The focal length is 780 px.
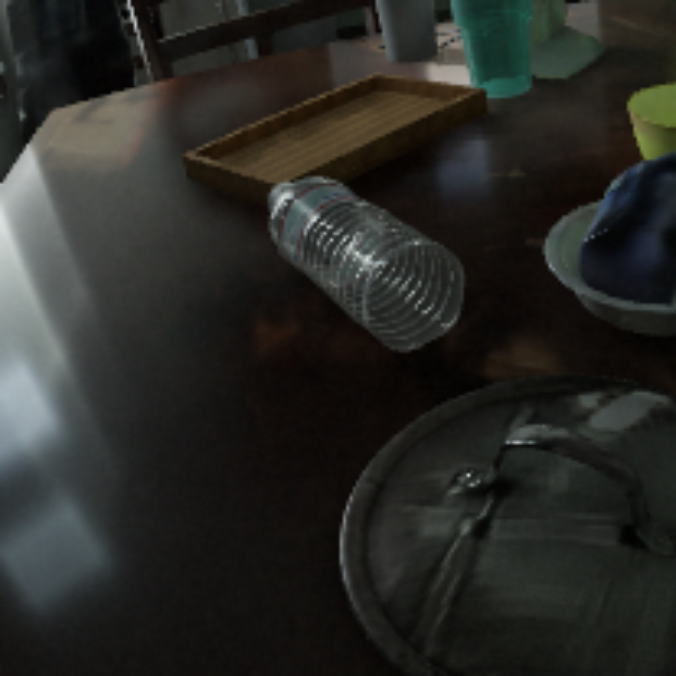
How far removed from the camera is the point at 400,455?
0.365 meters

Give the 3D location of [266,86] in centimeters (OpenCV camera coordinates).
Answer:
(-9.4, -32.5, 97.1)

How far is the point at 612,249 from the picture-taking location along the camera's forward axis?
0.406 meters

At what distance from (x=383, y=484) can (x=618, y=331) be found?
0.552 feet

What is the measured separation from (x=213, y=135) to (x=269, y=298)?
386 mm

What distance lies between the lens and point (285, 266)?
0.552m

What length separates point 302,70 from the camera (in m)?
1.009

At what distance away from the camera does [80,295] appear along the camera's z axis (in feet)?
1.884

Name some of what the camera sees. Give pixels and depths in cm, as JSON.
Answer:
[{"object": "pot lid", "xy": [579, 589], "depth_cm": 27.8}, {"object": "teal cup", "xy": [498, 21], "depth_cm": 71.5}]

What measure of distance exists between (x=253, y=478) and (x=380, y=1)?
0.729m

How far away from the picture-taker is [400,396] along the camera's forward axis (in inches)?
16.12

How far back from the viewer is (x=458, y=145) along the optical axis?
2.250 ft

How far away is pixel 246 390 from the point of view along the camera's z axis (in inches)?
17.26

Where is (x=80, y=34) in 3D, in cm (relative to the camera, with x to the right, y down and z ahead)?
(-65.4, -75.9, 178.7)
